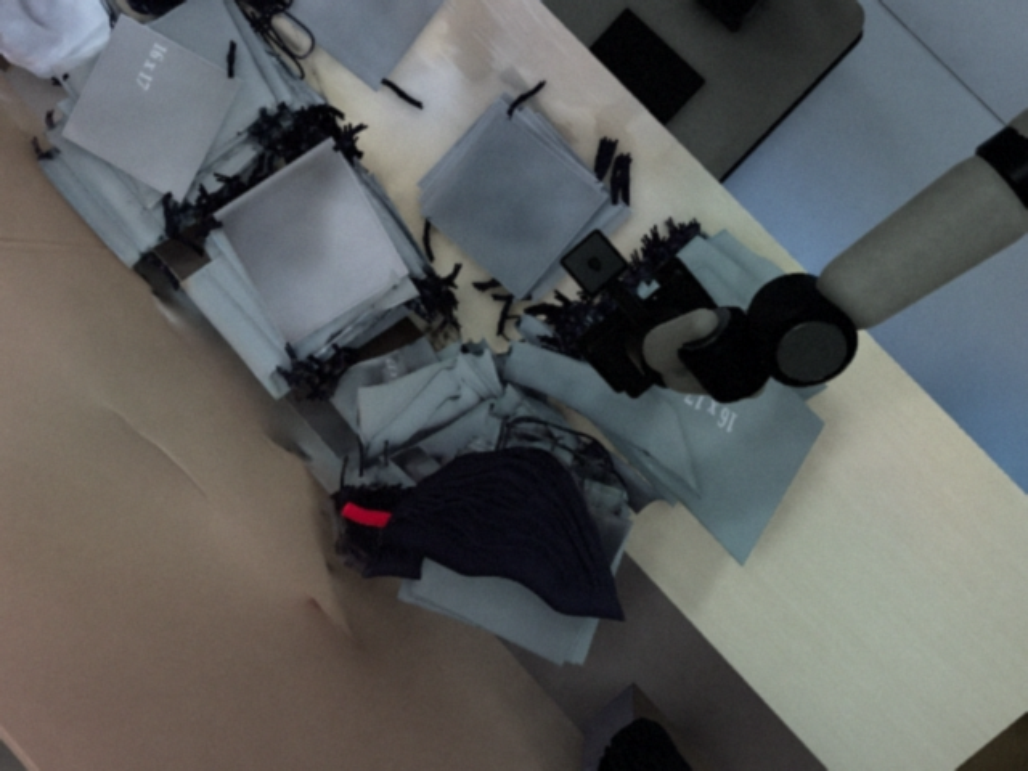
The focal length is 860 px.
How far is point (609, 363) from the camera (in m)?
0.734
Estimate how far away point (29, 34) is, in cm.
102.7
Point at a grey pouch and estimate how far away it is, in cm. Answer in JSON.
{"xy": [310, 280], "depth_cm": 94.0}
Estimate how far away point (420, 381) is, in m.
0.945
